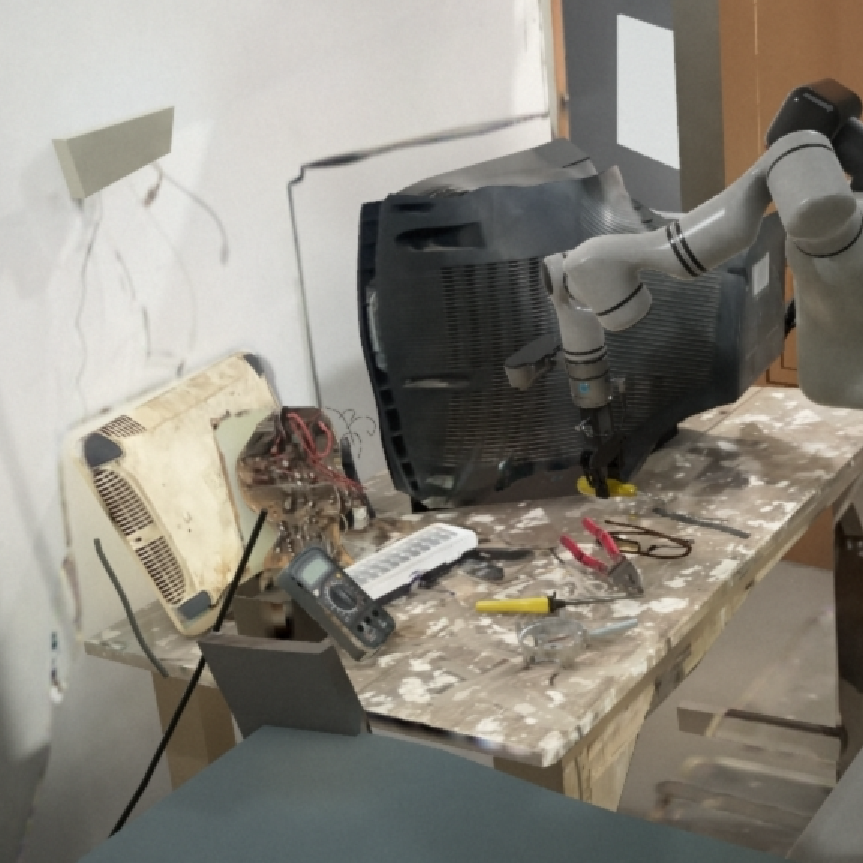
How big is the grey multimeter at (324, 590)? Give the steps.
Physical span ≈ 15.0 cm
Edges: (293, 558), (380, 646)
Span in pixels = √((380 - 293)² + (646 - 558)²) = 124 px
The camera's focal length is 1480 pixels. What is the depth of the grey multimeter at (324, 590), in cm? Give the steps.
Distance from the camera = focal length × physical span / span in pixels = 1480 × 15.0 / 124 = 179.0 cm
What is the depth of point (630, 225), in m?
2.195
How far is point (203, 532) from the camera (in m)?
1.930
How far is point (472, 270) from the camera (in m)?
2.098
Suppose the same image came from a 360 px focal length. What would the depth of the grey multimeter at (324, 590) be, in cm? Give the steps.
Distance from the camera = focal length × physical span / span in pixels = 360 × 15.0 / 124 = 43.5 cm
